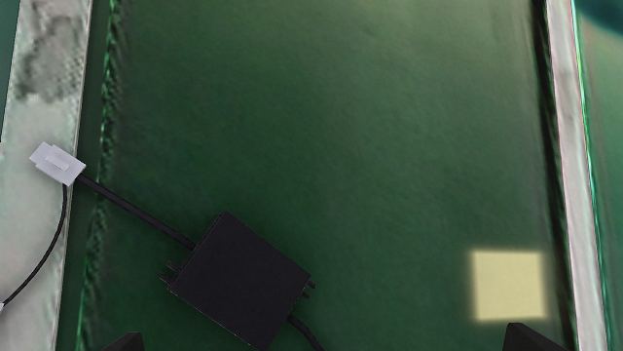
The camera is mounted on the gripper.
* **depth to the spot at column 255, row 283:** 11.4 inches.
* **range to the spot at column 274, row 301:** 11.5 inches.
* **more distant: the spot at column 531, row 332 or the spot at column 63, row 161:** The spot at column 63, row 161.
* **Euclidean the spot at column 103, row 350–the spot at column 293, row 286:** 8.2 inches.
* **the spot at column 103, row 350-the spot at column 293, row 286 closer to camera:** The spot at column 103, row 350.
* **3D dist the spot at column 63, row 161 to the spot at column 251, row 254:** 4.7 inches.
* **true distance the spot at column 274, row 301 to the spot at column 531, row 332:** 8.4 inches.
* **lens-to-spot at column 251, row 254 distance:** 11.4 inches.
